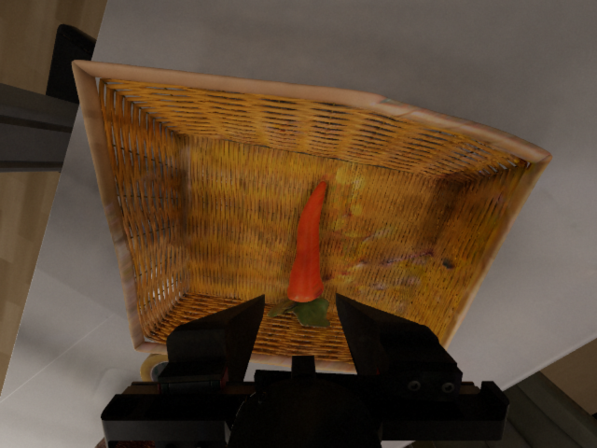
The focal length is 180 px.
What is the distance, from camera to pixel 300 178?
217mm

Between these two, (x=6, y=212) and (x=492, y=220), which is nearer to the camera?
(x=492, y=220)

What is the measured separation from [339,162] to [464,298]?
0.208 meters

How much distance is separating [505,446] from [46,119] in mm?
1368

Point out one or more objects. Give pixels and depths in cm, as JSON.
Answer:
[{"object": "orange carrot", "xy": [302, 303], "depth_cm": 24.4}, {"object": "yellow basket", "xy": [258, 193], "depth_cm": 22.4}]

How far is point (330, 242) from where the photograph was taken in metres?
0.240

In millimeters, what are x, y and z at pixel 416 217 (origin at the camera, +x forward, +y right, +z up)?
(228, 153, 8)

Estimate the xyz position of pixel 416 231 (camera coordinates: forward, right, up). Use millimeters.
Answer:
(234, 157, -11)

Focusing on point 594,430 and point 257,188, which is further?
point 594,430

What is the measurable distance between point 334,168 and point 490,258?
182 millimetres

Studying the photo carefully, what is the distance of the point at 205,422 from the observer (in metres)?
0.072

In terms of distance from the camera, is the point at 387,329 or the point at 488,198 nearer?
the point at 387,329

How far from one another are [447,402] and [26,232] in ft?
6.683

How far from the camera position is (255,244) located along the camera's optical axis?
24.5 cm

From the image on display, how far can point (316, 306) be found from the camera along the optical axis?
24.1 cm

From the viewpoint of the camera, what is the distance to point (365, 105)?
0.463 feet

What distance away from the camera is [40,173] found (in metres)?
0.981

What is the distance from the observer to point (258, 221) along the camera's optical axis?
235 mm
